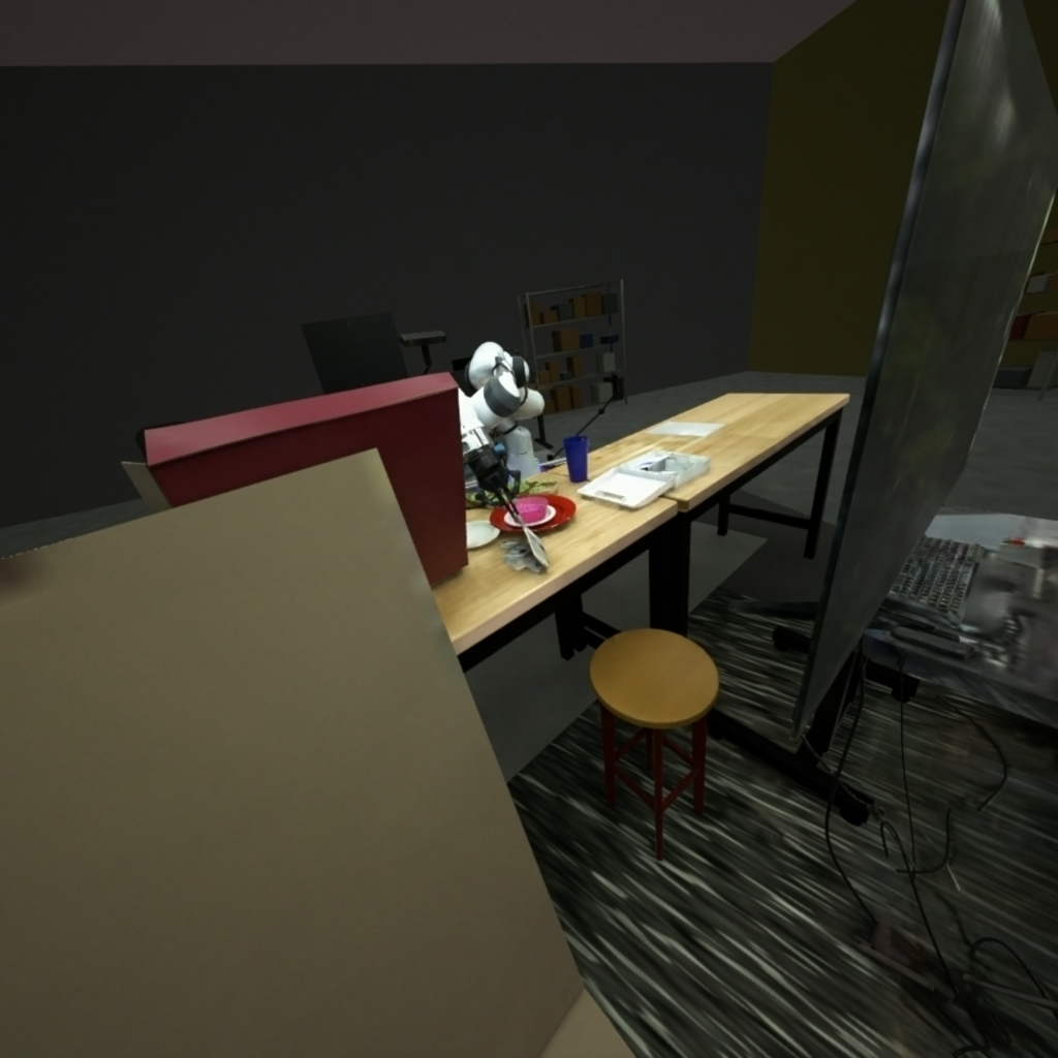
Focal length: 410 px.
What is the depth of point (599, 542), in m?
1.041
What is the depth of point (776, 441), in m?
1.544
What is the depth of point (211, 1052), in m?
0.527
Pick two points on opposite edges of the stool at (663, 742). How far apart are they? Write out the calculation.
Actual span: about 29.8 cm
Opposite edges: (603, 750), (706, 737)
Span in the image = sqrt((706 - 603)^2 + (750 - 737)^2) = 104 px
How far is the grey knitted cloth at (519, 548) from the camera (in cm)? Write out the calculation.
Actual span: about 11.0 cm
Opposite edges: (504, 561), (536, 535)
Span in the image = sqrt((536 - 504)^2 + (561 - 535)^2) = 41 px
Depth = focal length * actual span / span in the image = 410 * 11.0 / 41 = 110.0 cm
